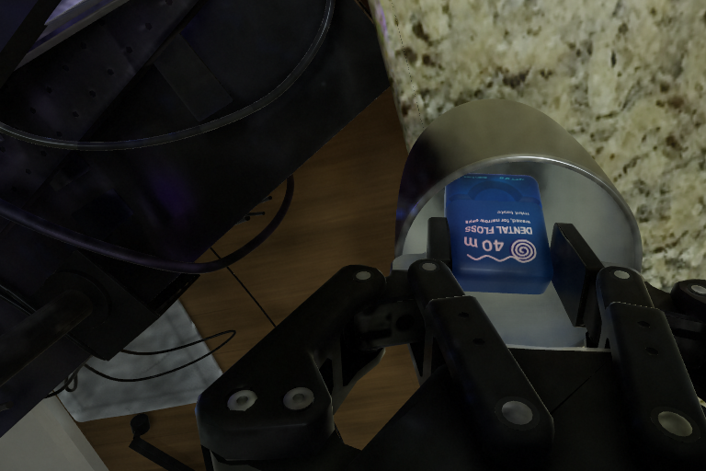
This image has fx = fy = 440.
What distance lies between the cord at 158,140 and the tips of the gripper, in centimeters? Around 26.7 cm
